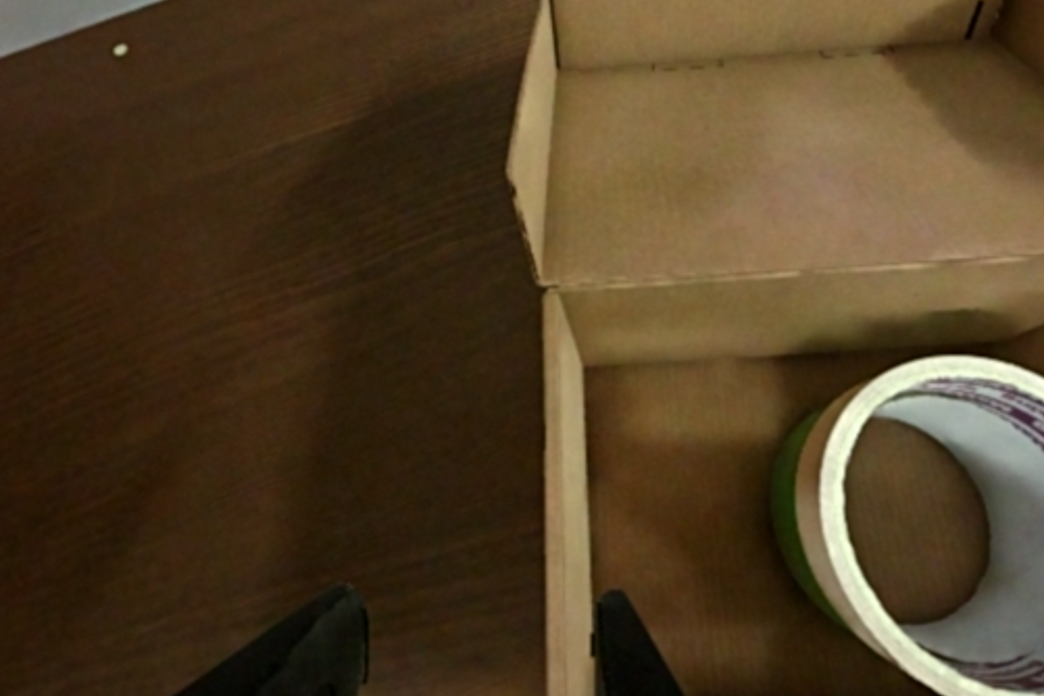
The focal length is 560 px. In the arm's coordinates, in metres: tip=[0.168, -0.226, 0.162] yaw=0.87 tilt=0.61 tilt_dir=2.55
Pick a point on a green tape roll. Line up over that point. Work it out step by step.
Green tape roll: pixel (1017, 580)
Spot straight below the gripper: (572, 541)
Offset right in the image ≈ 0.156 m
Offset up in the image ≈ -0.011 m
Image right, in the arm's axes = (cos(yaw), sin(yaw)) = (cos(0.87), sin(0.87)) = (0.645, 0.764)
Image up, in the arm's axes = (-sin(yaw), cos(yaw)) = (-0.764, 0.645)
Move = offset right × image right + offset up × image up = 0.156 × (0.645, 0.764) + (-0.011) × (-0.764, 0.645) = (0.109, 0.112) m
Target = tip + move = (0.168, -0.226) + (0.109, 0.112) = (0.277, -0.114) m
Distance to move = √(0.109² + 0.112²) = 0.156 m
Lined up already (within 0.02 m)? 0.156 ≥ 0.02, so no
